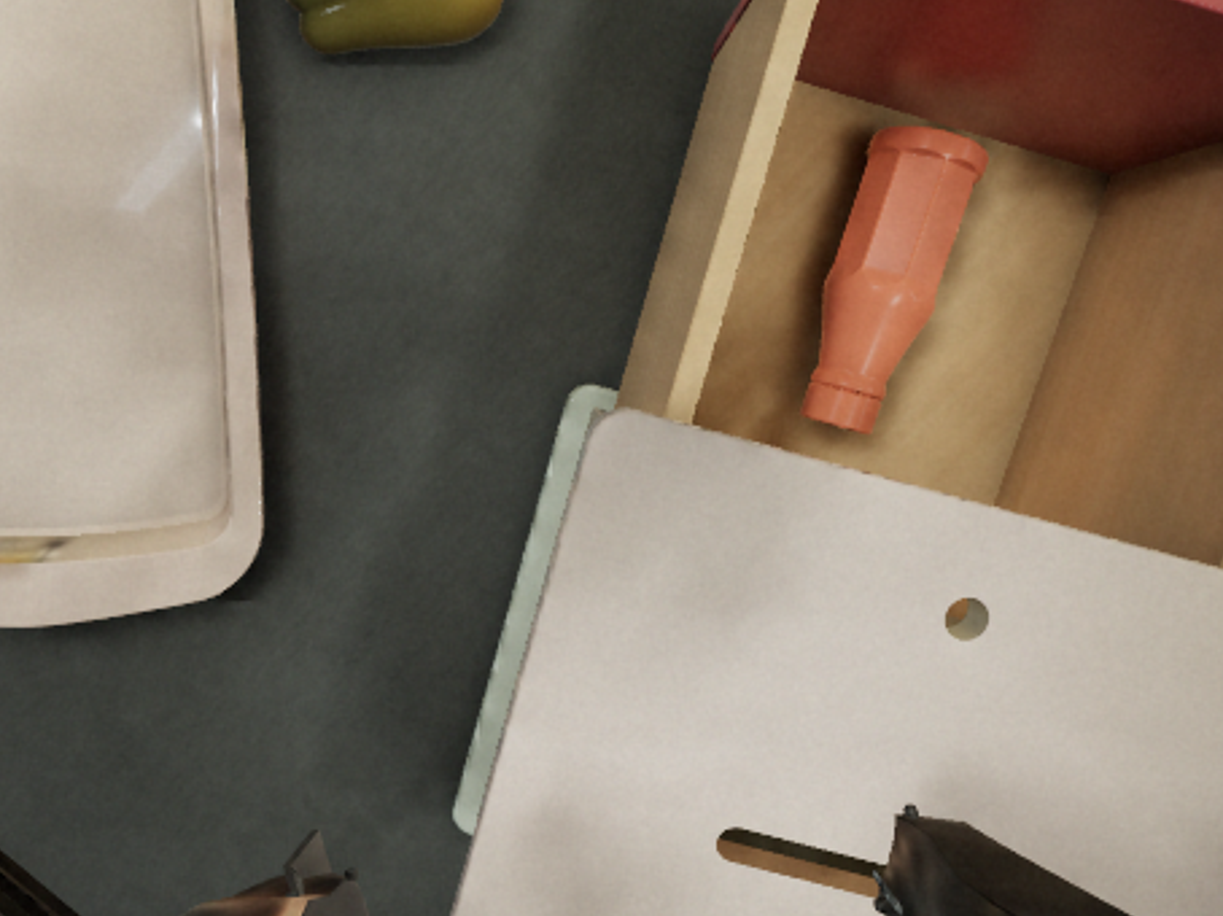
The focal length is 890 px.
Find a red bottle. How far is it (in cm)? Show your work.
Position in the image: (925, 219)
Opposite edges: (837, 426), (936, 129)
Size in pixels = √((936 - 837)² + (426 - 129)²) = 313 px
Real size ≈ 7.5 cm
Depth = focal length × real size / size in pixels = 890 × 7.5 / 313 = 21.3 cm
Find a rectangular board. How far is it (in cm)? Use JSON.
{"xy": [57, 416], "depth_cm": 26.6}
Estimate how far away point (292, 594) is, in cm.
27.7
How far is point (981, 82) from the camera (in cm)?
21.0
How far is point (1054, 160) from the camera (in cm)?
24.4
